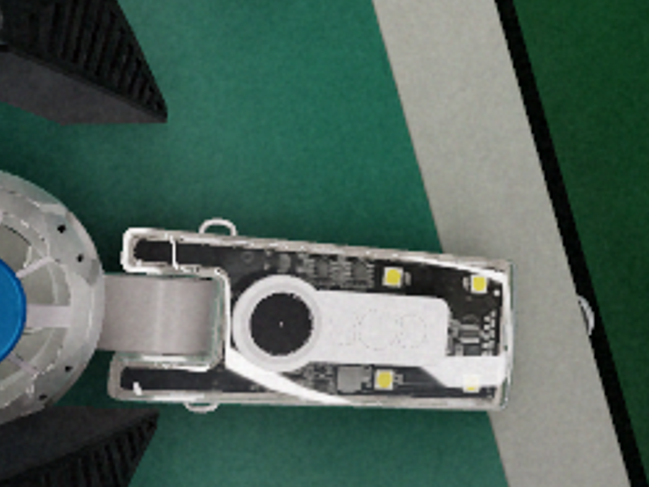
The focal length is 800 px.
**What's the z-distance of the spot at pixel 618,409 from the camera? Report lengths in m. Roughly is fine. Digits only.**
0.27

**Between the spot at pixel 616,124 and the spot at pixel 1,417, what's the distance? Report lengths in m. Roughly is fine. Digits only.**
0.21

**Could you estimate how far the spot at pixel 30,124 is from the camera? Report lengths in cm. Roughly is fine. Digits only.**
23

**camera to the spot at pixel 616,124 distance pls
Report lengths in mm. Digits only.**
278

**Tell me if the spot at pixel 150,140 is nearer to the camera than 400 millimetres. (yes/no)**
Yes

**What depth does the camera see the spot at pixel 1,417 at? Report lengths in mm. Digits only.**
186

